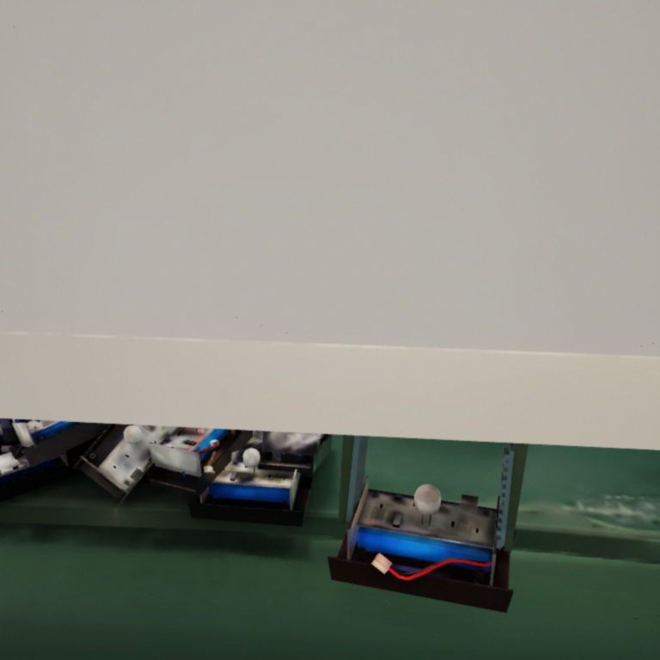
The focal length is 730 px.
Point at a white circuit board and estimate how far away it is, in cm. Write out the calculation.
Position in the image: (380, 504)
Edges: (351, 517), (497, 541)
Apparent size = sqrt((497 - 351)^2 + (541 - 517)^2) = 148 px
Real size ≈ 7.1 cm
Depth = focal length * real size / apparent size = 730 * 7.1 / 148 = 35.0 cm
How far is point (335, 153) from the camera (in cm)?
19.3
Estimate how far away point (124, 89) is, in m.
0.191
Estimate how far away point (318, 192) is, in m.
0.198
